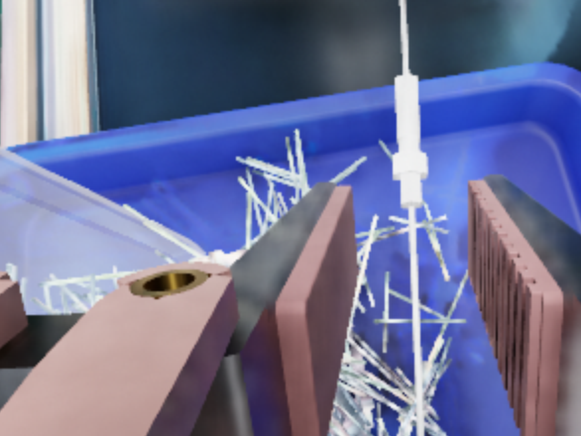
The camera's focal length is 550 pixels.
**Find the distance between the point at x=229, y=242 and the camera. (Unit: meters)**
0.238 m

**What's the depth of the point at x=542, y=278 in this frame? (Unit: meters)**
0.053 m

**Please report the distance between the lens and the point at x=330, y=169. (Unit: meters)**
0.243 m

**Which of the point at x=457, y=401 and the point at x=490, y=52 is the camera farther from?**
the point at x=490, y=52

